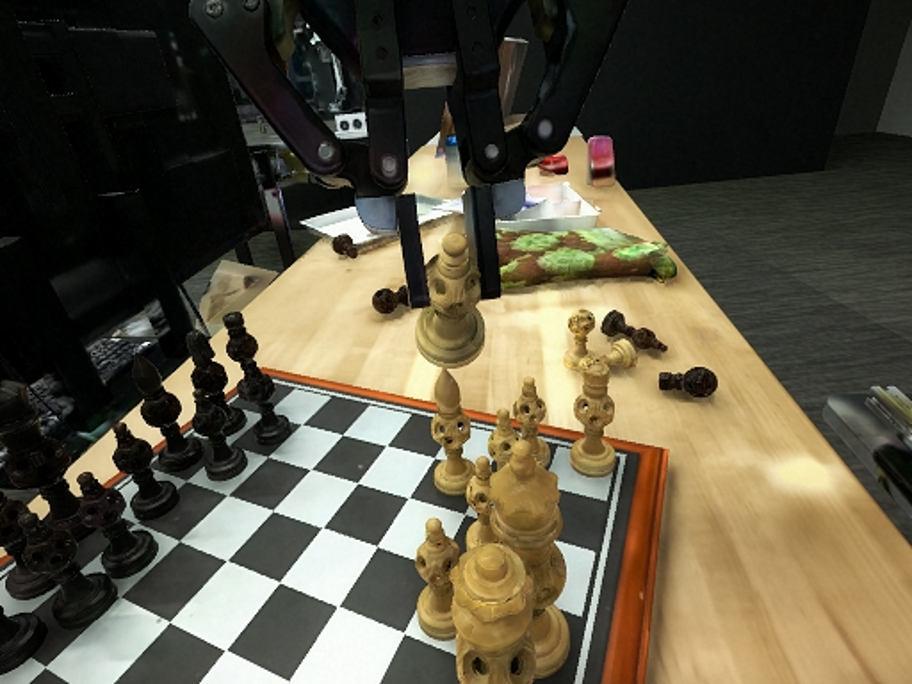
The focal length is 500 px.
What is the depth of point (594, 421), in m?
0.31
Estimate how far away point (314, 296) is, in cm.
68.2
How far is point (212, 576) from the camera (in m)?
0.28
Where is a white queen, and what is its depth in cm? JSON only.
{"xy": [496, 576], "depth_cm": 15.4}
